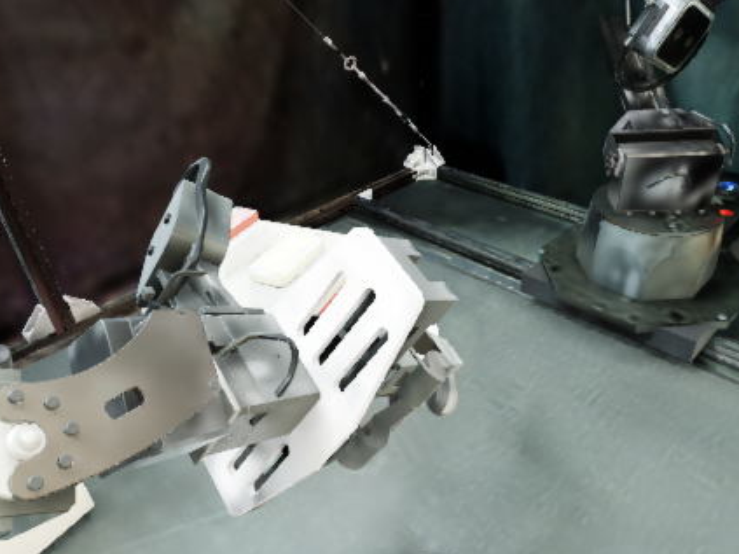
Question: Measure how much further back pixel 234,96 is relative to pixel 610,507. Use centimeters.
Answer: 27.9

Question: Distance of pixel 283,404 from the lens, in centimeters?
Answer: 21.9

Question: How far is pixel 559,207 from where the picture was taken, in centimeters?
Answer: 81.3

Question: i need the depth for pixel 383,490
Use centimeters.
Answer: 45.4

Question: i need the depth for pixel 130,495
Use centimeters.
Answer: 46.6

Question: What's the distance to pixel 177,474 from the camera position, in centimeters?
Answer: 48.1

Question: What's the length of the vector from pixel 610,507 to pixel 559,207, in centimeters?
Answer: 47.9

